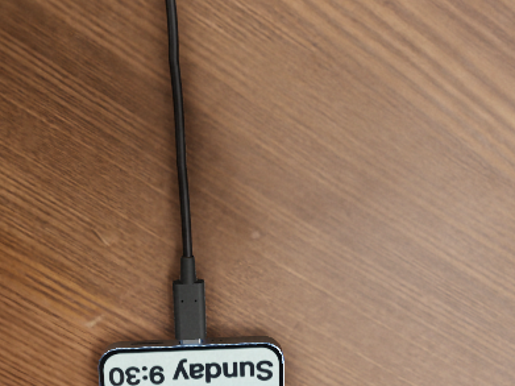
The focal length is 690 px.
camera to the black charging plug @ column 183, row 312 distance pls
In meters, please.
About 0.254 meters

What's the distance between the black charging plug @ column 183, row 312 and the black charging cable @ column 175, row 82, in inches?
About 3.3 inches

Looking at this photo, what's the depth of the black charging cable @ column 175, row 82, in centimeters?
About 23.6 centimeters

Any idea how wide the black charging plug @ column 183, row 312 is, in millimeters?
About 12 millimeters

